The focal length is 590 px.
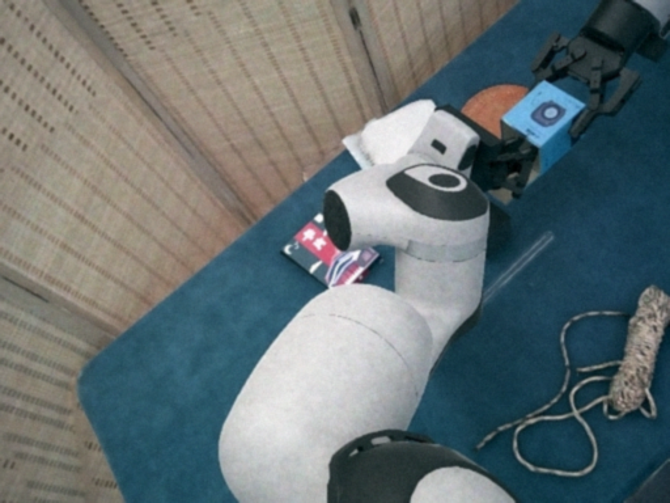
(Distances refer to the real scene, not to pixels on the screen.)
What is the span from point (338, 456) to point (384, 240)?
344 mm

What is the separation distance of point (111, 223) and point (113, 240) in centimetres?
3.5

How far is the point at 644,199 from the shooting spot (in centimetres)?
90.1

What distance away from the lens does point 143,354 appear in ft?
3.395

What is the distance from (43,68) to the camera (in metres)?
1.038

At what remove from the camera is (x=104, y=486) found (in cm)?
120.7

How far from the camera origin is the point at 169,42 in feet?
3.772

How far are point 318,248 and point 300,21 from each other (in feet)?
1.451

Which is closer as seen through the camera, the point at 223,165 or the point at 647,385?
the point at 647,385

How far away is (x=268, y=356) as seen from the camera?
14.99 inches

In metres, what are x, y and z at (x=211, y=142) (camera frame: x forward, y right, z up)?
(1.409, -0.295, 0.260)

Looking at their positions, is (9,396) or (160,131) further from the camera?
(160,131)

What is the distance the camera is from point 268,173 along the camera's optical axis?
59.93 inches

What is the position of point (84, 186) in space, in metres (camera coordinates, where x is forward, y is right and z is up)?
(1.141, -0.483, 0.125)

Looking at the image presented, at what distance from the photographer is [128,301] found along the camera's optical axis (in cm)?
127.9

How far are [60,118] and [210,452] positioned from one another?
0.654 meters

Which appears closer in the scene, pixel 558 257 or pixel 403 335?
pixel 403 335
